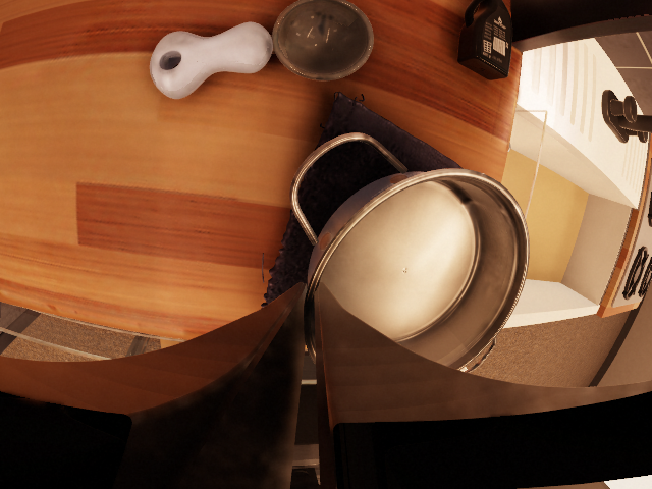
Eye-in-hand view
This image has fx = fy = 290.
Input: Is the separation between the silver metal pot at pixel (462,259) and the camera under 7 cm? Answer in JSON.
Output: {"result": false}
Input: So how far away from us is the point at (505,122) in this picture, in cm? Answer in JSON.
Output: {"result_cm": 12.9}
Input: From the camera's point of view, is the point at (481,131) more than 20 cm away? Answer in JSON.
Output: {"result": false}
Input: Please tell me the depth of the point at (454,341) as seen from the camera. (in cm) Answer in JSON.
Output: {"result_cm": 12.4}
Input: In this picture, how far from the camera is the point at (94,106), in cm? Answer in JSON.
Output: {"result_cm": 8.3}
